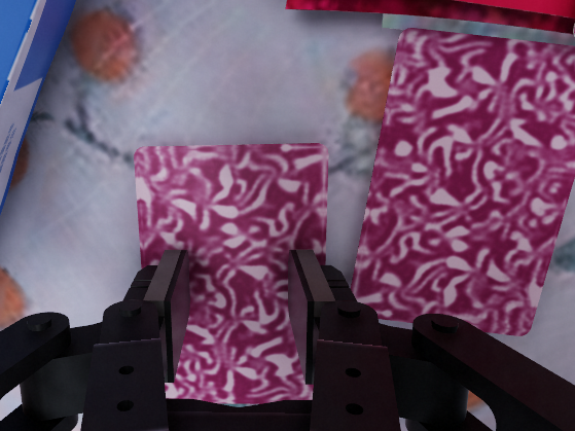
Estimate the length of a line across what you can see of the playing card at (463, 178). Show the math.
True span ~ 5.7 cm
Opposite edges: (374, 161), (568, 199)
Span in the image = sqrt((568 - 374)**2 + (199 - 161)**2) = 198 px
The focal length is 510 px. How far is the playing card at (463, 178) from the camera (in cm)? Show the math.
Depth = focal length * true span / span in the image = 510 * 5.7 / 198 = 14.7 cm
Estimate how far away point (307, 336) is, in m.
0.121
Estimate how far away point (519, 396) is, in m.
0.083
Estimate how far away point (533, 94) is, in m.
0.142
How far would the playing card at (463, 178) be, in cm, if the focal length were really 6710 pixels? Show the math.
Depth = focal length * true span / span in the image = 6710 * 5.7 / 198 = 193.2 cm
